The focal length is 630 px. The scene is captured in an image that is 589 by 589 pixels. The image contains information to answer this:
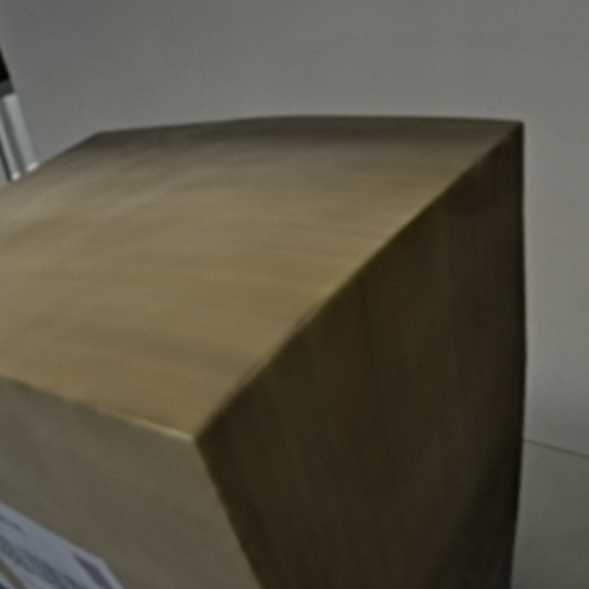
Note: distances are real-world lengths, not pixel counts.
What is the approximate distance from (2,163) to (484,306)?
505 millimetres

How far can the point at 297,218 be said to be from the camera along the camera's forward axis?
8.9cm

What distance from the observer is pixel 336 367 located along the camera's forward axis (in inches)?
2.83

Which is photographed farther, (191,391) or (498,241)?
(498,241)

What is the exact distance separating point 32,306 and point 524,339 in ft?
0.355

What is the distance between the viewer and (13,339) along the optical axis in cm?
7.8

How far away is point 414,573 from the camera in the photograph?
0.333 feet

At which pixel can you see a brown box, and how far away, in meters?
(217, 466), 0.055 meters

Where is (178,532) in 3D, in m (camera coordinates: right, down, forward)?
(-0.014, 0.026, 0.066)

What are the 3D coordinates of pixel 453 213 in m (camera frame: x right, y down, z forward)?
(0.024, -0.013, 0.096)

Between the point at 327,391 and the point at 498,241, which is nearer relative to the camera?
the point at 327,391

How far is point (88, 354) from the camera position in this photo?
0.225 ft

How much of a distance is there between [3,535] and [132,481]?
8.7 centimetres

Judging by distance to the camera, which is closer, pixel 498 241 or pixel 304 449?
pixel 304 449

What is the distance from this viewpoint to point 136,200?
0.115 meters

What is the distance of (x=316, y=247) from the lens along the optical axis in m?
0.079

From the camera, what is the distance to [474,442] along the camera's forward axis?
0.396 ft

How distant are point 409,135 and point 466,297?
35 mm
